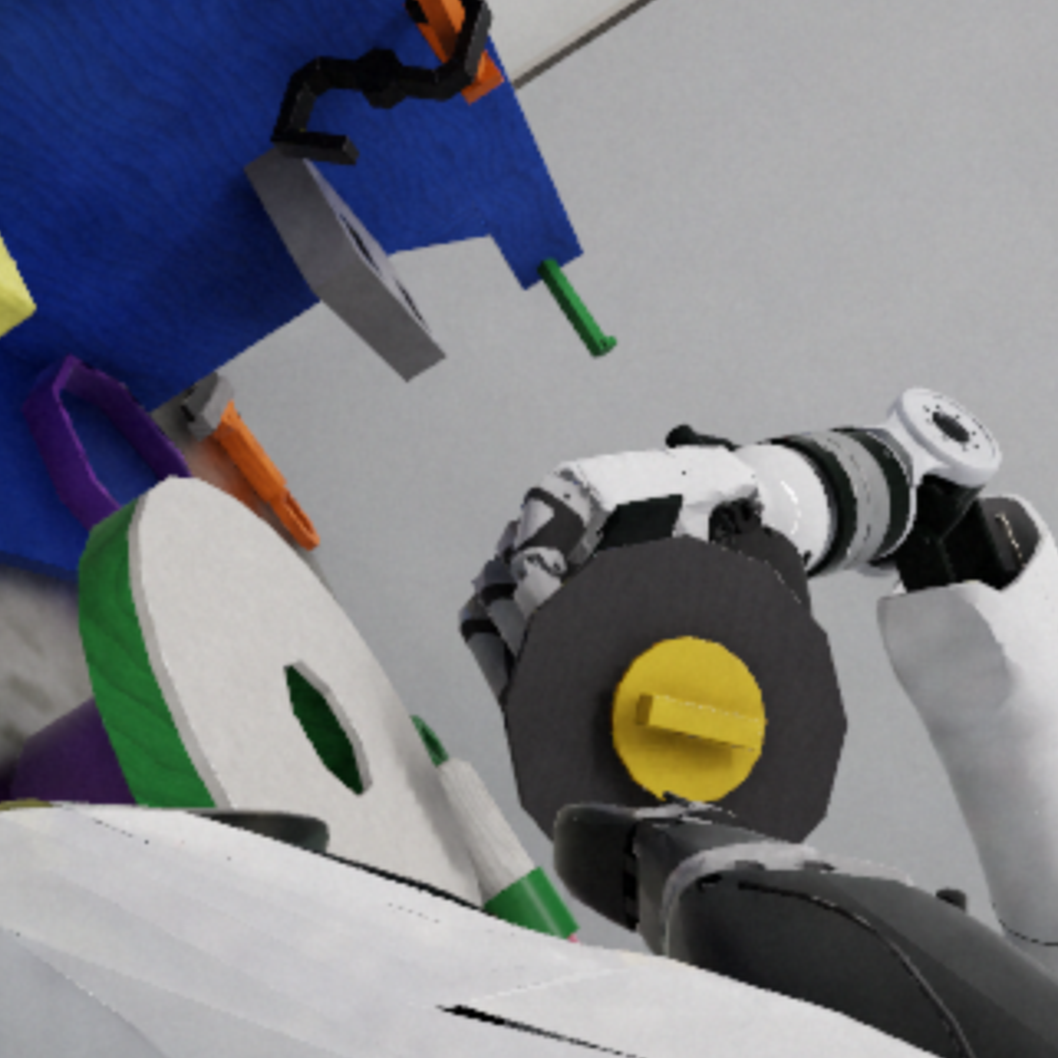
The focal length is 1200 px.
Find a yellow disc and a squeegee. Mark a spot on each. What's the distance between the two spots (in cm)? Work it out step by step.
Yellow disc: pixel (703, 743), depth ≈ 30.4 cm
Squeegee: pixel (219, 423), depth ≈ 54.8 cm
Gap in the image plane ≈ 19.9 cm
Depth gap = 54.8 − 30.4 = 24.4 cm
Distance = √(gap in the image plane² + depth gap²) = √(19.9² + 24.4²) = 31.5 cm
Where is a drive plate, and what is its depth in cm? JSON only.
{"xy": [792, 660], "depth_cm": 32.0}
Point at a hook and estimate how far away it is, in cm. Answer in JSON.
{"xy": [380, 67], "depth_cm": 31.6}
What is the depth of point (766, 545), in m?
0.398
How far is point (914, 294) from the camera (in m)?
1.001
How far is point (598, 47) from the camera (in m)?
1.135
